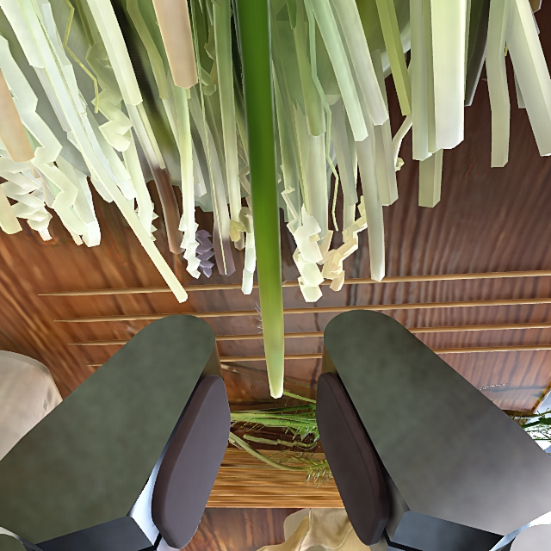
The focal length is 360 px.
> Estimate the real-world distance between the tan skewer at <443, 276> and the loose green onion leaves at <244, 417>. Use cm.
12.9 centimetres
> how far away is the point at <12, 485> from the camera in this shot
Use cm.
6.3 centimetres
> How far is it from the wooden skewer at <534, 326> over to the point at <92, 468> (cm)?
18.8 centimetres
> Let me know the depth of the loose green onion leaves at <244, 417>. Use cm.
20.3 centimetres
